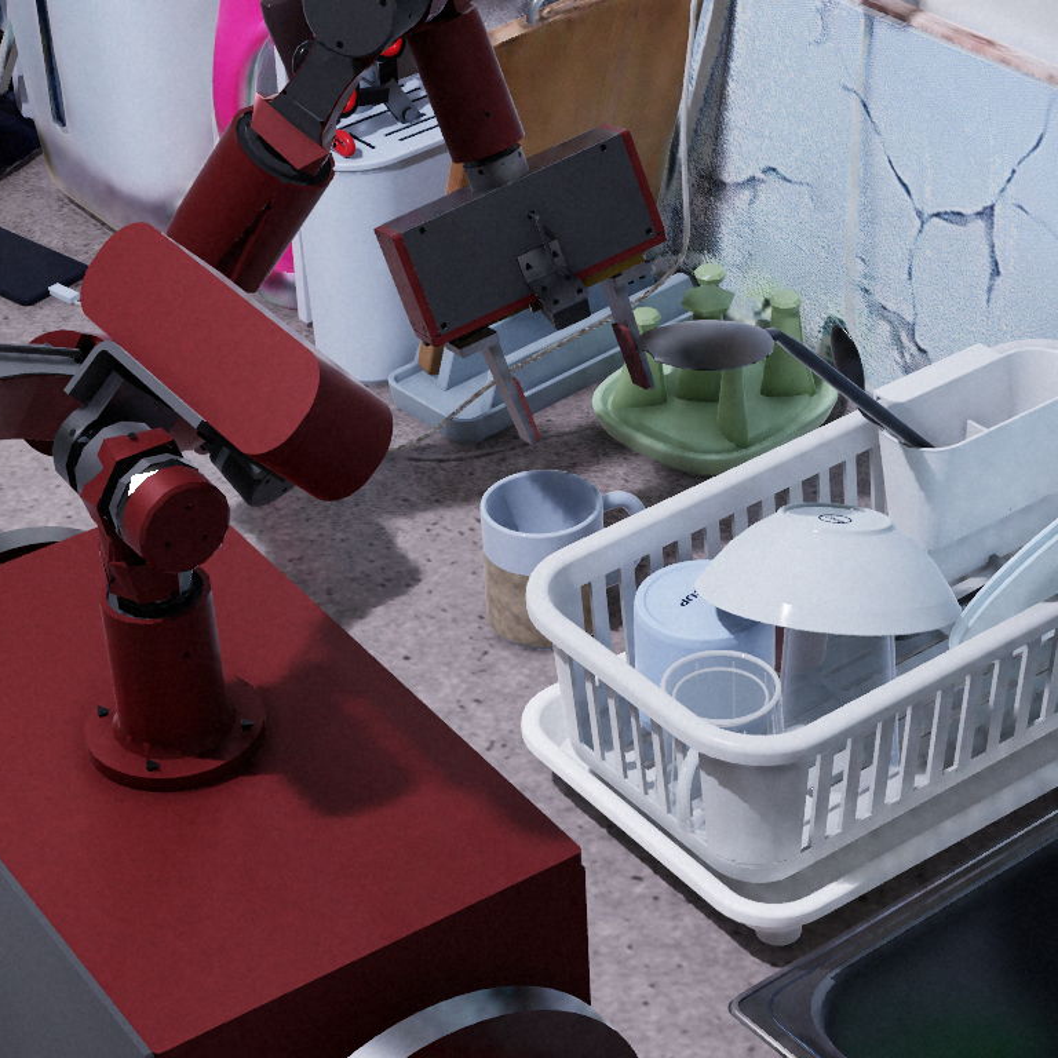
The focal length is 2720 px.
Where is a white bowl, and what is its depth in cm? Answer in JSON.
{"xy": [849, 583], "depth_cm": 148.7}
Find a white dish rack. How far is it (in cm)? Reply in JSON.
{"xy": [949, 761], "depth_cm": 157.4}
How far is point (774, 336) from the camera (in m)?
1.512
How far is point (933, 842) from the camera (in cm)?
151.9
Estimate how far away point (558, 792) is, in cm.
165.6
